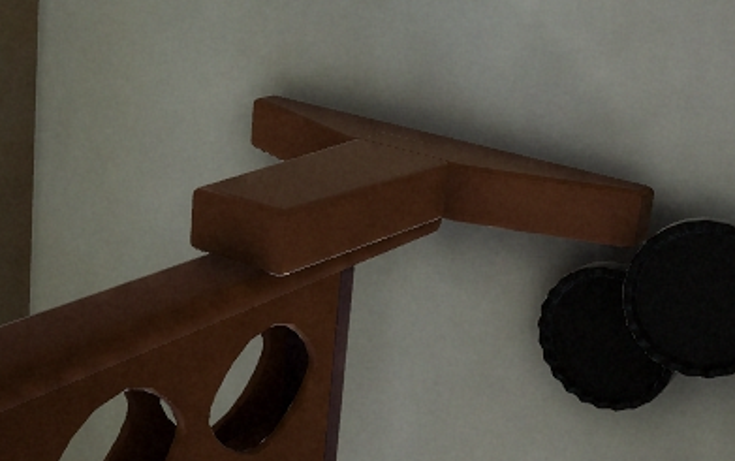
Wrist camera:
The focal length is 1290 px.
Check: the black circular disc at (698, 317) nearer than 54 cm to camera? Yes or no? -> yes
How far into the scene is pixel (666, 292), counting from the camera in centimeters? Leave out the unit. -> 25.5
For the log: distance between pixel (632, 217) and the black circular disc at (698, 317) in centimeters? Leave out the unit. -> 2.4
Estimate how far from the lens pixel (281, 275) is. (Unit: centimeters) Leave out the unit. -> 22.8
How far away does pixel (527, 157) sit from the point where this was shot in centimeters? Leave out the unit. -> 27.6
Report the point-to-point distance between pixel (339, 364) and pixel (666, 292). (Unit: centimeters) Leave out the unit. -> 6.7
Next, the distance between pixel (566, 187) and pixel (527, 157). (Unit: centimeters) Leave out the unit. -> 1.8
